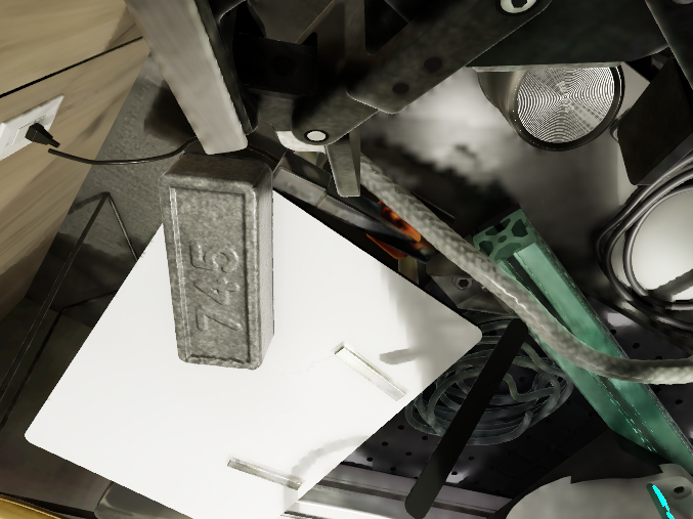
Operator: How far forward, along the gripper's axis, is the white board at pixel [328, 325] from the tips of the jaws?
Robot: about 165 mm
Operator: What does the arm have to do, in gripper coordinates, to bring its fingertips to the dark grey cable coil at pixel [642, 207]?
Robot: right: 130 mm, up: 53 mm, forward: 152 mm
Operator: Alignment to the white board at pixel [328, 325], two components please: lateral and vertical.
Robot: left: 77 mm, down: 21 mm
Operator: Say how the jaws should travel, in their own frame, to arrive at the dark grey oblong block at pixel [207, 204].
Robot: left: 127 mm, up: 24 mm, forward: 72 mm
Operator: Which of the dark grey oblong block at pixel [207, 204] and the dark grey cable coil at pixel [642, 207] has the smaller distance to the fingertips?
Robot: the dark grey oblong block
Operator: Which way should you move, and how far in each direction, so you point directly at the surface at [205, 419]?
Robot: left: 172 mm, down: 76 mm
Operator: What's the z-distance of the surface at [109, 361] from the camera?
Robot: about 337 mm
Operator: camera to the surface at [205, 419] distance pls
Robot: about 358 mm
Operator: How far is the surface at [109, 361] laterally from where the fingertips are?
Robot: left: 228 mm
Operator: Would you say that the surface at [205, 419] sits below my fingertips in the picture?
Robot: yes
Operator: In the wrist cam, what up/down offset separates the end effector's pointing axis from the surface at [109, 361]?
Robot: down: 41 mm
